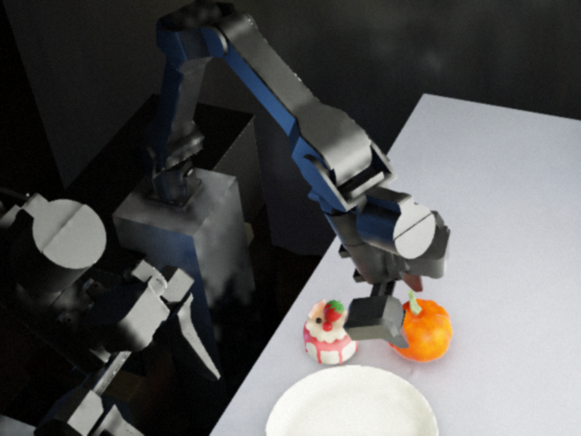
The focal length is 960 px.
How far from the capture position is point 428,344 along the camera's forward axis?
3.753 ft

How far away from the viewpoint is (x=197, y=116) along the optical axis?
1.718 m

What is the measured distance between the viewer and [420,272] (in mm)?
1069

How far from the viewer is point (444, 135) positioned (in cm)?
150.3

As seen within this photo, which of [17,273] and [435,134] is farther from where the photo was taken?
[435,134]

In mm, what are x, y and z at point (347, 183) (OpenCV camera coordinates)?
(62, -37, 1045)

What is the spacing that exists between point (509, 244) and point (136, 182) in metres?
0.631

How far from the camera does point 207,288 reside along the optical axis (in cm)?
147.3

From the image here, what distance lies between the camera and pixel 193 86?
122.8 cm

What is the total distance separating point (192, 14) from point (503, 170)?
0.558m

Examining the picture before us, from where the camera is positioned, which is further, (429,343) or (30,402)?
(30,402)

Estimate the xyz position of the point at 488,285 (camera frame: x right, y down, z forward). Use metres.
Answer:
(0.260, 0.089, 1.263)

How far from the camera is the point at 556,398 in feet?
3.682

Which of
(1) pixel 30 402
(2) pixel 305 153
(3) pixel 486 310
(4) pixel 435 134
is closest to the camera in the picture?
(2) pixel 305 153

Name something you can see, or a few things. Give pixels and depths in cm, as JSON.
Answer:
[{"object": "cake", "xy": [328, 324], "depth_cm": 116.4}]

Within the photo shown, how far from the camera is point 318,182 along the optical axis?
1.011 meters

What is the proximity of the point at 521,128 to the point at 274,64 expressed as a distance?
590 mm

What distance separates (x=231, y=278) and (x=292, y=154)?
0.543 m
